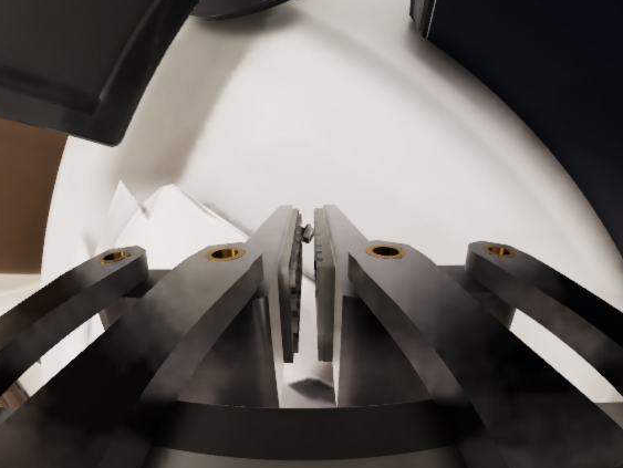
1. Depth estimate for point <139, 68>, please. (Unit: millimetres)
148 mm
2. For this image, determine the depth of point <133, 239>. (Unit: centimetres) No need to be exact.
21 cm
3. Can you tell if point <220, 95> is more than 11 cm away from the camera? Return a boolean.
true
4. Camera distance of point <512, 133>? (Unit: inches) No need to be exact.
7 in
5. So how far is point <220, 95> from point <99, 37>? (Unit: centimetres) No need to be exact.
13 cm
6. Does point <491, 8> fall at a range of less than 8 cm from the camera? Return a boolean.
false
